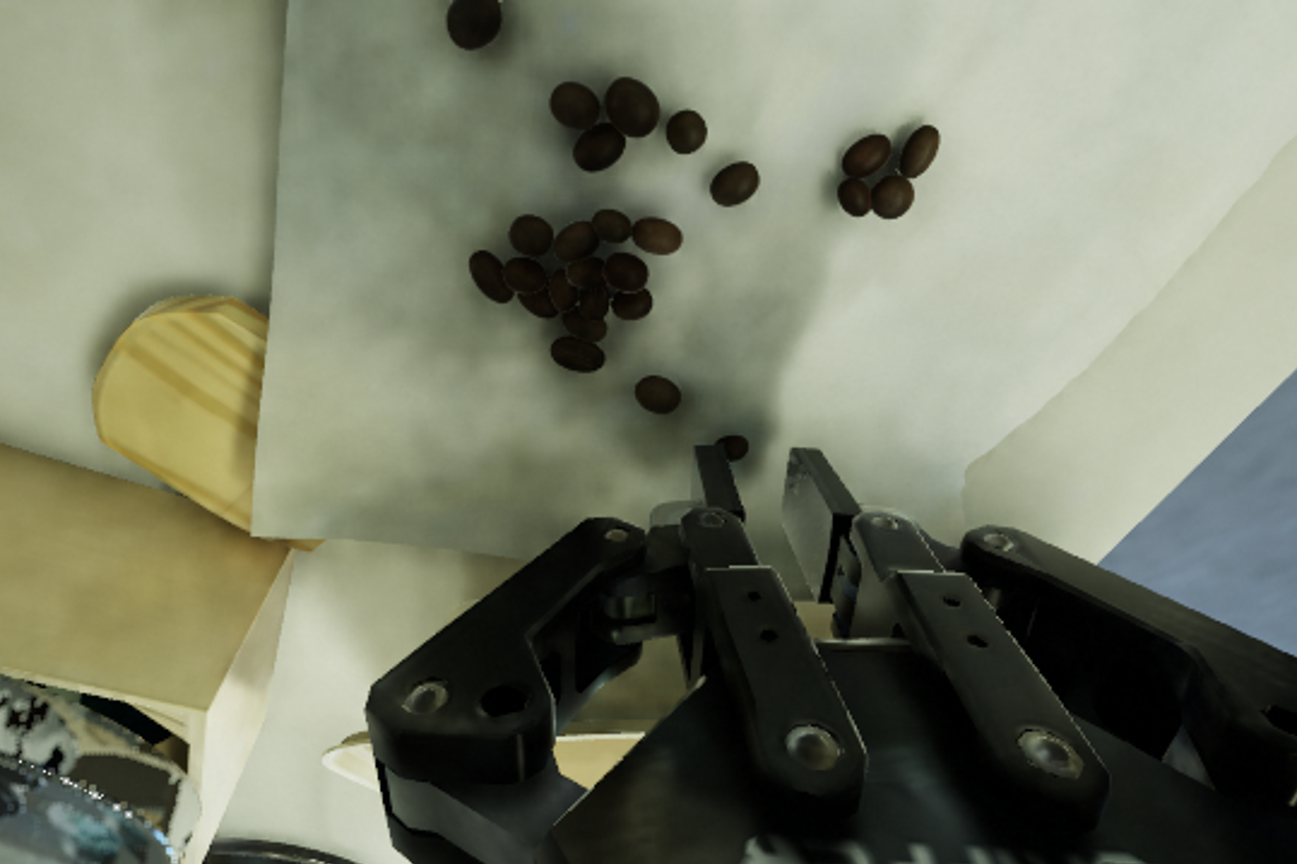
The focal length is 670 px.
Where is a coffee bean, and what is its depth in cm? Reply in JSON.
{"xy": [619, 99], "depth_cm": 12.2}
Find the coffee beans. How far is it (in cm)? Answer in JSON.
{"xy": [920, 157], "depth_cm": 12.7}
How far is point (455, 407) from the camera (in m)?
0.169
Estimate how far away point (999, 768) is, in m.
0.070
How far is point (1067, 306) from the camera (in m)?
0.149
